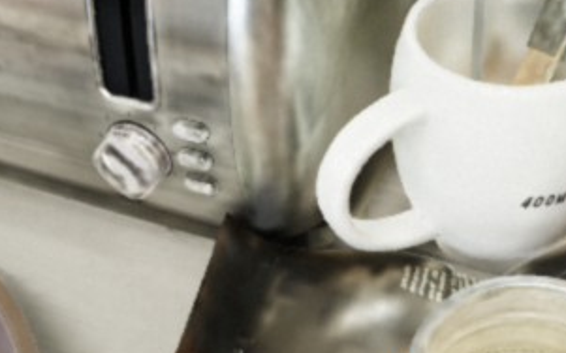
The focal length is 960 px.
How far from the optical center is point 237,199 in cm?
43.5

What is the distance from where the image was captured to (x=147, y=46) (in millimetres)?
407

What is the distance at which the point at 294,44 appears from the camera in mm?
388

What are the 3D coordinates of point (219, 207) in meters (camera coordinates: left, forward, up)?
(0.030, 0.447, -0.015)

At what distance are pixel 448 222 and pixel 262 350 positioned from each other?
0.318 ft

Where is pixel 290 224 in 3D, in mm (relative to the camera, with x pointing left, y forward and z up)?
(-3, 444, -22)

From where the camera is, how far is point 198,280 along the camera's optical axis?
0.463m

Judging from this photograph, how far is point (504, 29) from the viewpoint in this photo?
44.9 cm

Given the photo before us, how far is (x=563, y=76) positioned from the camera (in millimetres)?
452

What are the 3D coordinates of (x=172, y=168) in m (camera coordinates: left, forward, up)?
(0.050, 0.438, 0.004)

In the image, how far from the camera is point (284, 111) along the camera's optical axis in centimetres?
40.1

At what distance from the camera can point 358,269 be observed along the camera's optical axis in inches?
17.00

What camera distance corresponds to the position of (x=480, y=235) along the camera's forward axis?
1.350 feet
